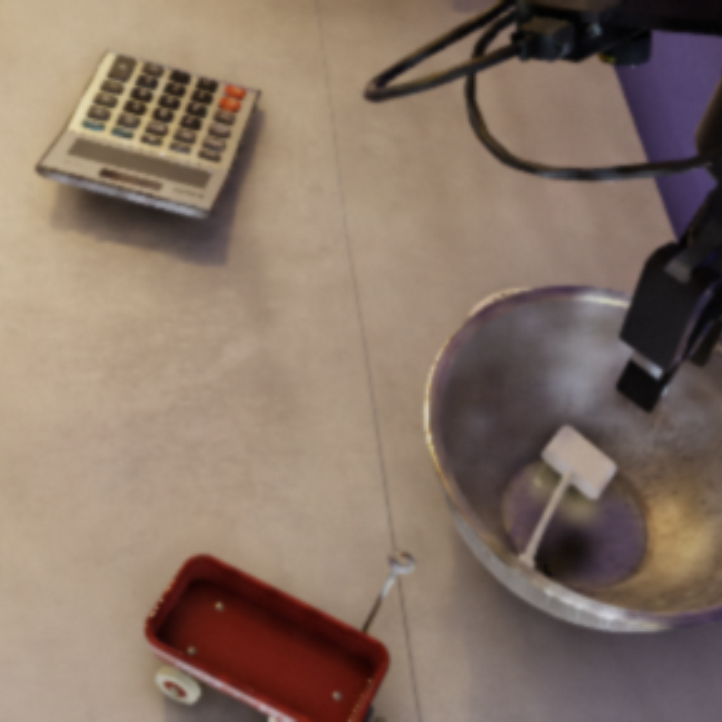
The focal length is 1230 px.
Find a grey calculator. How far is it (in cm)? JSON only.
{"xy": [136, 129], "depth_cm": 74.3}
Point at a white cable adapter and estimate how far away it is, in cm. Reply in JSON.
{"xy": [582, 470], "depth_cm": 65.6}
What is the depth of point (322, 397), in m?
0.67
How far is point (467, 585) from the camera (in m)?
0.62
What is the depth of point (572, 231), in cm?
79.7
